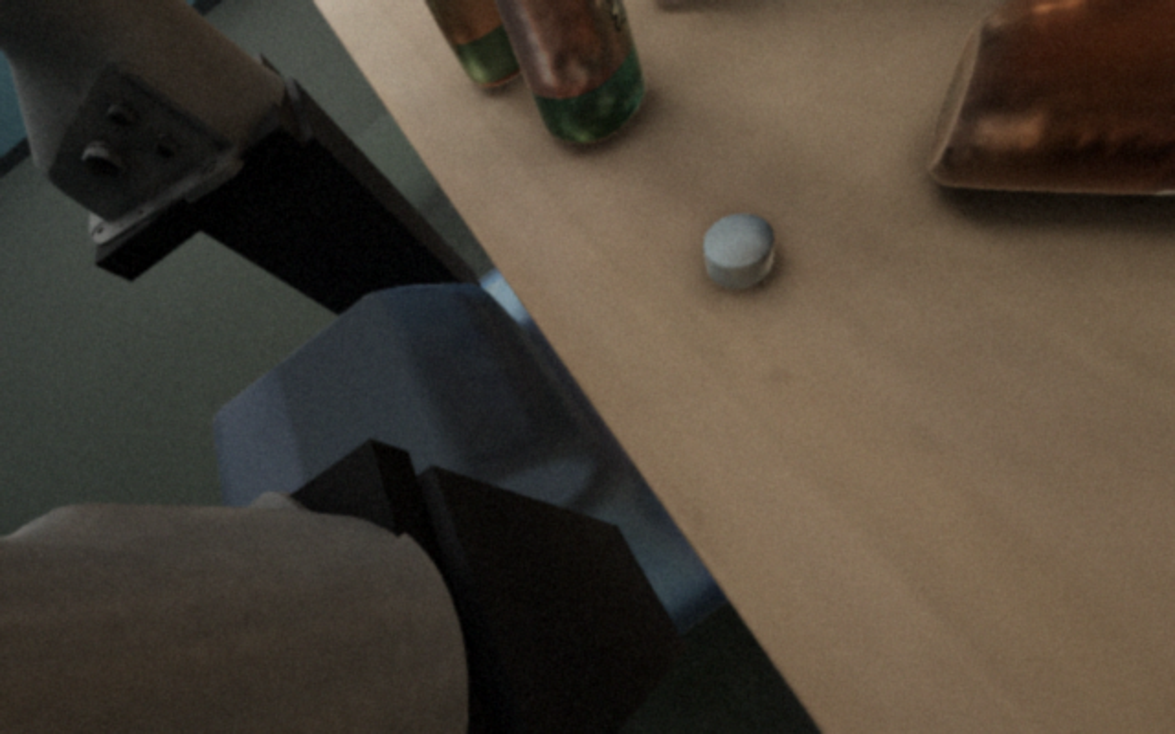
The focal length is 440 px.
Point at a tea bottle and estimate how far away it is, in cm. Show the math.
Pixel: (577, 66)
Edges: (525, 77), (635, 41)
Span in the image = √((635 − 525)² + (77 − 41)²) = 116 px
Actual span ≈ 6.3 cm
Depth = focal length × actual span / span in the image = 440 × 6.3 / 116 = 23.9 cm
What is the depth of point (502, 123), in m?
0.314
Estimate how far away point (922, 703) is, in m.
0.131
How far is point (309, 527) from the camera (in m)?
0.169
